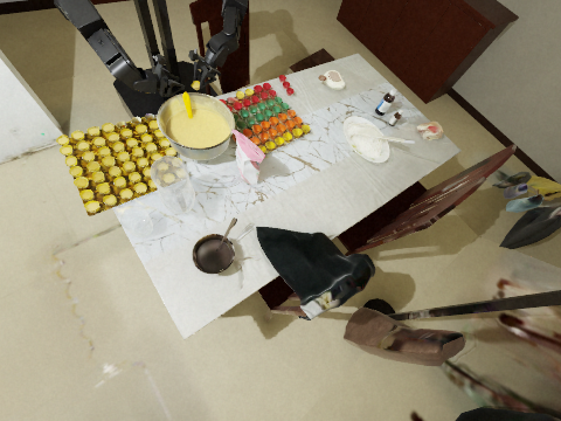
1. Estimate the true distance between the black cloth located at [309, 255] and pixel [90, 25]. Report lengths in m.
1.074 meters
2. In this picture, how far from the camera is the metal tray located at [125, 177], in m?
0.980 meters
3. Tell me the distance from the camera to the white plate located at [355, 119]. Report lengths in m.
1.332 meters
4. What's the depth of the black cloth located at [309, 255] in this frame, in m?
0.975 meters
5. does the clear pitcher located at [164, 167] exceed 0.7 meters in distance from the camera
Yes
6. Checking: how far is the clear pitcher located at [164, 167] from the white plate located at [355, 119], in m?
0.965 meters
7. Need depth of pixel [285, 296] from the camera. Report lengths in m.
1.258 meters
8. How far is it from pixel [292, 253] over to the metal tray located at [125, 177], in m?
0.684 meters
